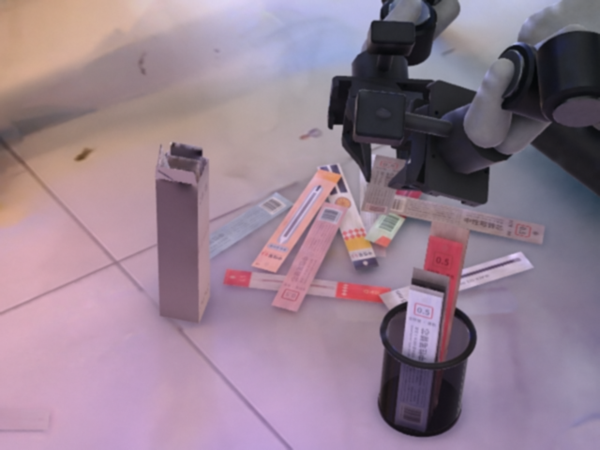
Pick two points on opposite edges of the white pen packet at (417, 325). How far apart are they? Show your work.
Real span ≈ 3.2 cm
Opposite edges: (405, 324), (438, 328)
Span in the image = sqrt((438 - 405)^2 + (328 - 324)^2) = 33 px
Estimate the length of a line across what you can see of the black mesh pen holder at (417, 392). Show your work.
Real span ≈ 7.8 cm
Opposite edges: (382, 365), (464, 376)
Span in the image = sqrt((464 - 382)^2 + (376 - 365)^2) = 83 px
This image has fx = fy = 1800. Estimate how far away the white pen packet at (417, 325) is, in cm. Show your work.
Distance from the camera = focal length * real span / span in the image = 1800 * 3.2 / 33 = 174.5 cm
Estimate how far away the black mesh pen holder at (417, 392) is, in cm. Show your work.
Distance from the camera = focal length * real span / span in the image = 1800 * 7.8 / 83 = 169.2 cm
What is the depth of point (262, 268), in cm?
189.5
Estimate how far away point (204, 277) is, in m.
1.822
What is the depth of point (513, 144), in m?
1.529
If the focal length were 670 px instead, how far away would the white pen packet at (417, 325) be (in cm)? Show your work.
Distance from the camera = focal length * real span / span in the image = 670 * 3.2 / 33 = 65.0 cm
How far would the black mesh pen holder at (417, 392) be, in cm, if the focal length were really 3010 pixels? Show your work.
Distance from the camera = focal length * real span / span in the image = 3010 * 7.8 / 83 = 282.9 cm
